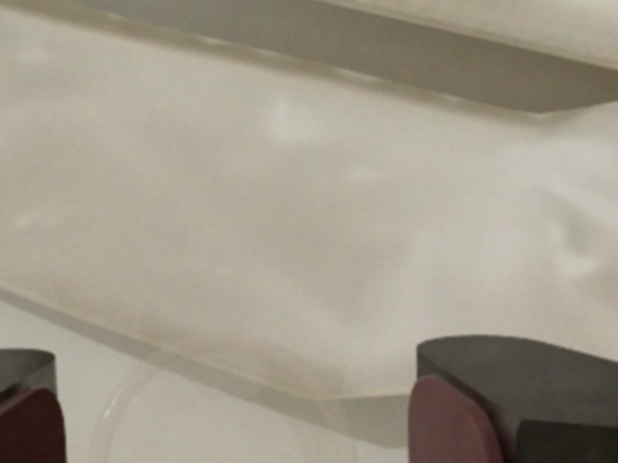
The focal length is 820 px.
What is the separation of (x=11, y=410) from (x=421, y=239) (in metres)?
0.086

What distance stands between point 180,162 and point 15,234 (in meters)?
0.036

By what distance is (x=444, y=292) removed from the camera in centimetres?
15.7

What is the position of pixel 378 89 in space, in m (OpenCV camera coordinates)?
(0.015, -0.031, 0.179)

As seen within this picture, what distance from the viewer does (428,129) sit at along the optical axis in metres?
0.174

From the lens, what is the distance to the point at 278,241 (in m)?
0.157

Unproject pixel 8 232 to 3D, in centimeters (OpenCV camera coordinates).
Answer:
(-6.0, 0.0, 15.9)

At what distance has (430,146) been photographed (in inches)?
6.76

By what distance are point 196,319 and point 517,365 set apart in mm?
62

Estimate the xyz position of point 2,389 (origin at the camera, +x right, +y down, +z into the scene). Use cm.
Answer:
(-4.1, 2.1, 10.6)

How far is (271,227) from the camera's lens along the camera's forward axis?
6.21 inches

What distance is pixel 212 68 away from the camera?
17.8 cm

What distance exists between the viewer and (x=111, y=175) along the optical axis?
0.532 feet

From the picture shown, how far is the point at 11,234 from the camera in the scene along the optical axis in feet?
0.521

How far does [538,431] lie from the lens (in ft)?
0.294
